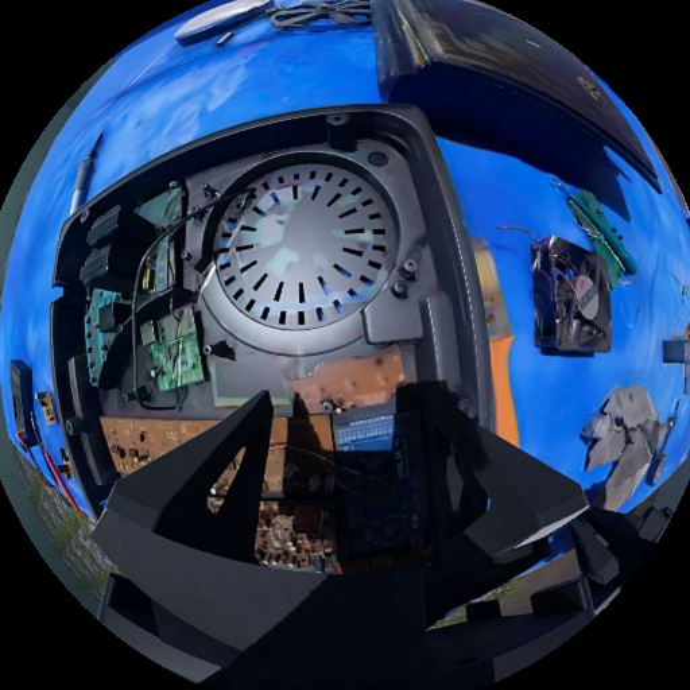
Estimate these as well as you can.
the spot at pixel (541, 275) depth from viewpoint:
14.0 cm.
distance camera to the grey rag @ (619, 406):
13.8 cm.
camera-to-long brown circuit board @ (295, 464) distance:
13.6 cm.
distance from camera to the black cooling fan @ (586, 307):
12.4 cm.
